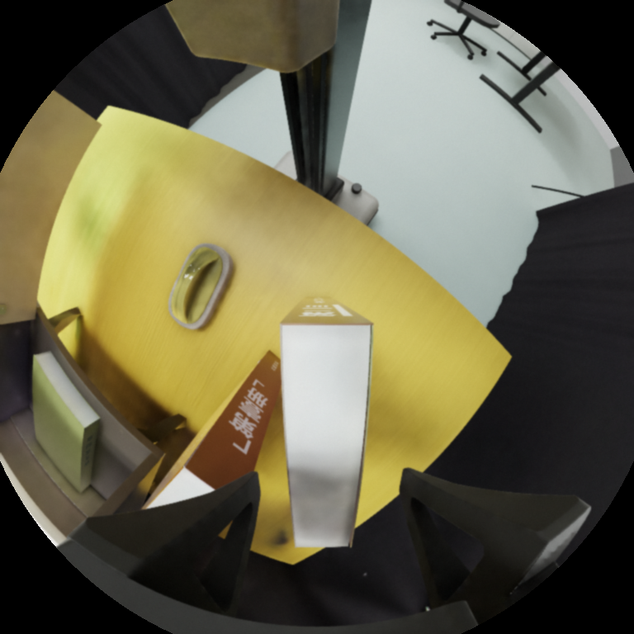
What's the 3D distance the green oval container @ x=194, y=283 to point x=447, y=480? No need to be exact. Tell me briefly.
It comes to 41 inches.

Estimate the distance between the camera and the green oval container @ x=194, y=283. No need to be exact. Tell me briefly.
It's about 12 inches away.

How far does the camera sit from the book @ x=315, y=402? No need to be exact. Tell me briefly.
Roughly 4 inches.

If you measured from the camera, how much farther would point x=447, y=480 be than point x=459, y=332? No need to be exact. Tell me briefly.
13 inches more distance.

